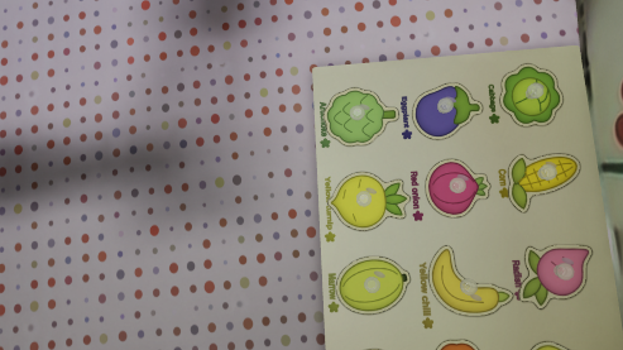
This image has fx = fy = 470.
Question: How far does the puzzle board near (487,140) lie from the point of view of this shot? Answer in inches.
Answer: 15.4

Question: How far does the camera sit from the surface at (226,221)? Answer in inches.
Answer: 15.7

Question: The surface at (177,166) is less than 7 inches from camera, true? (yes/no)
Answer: No.

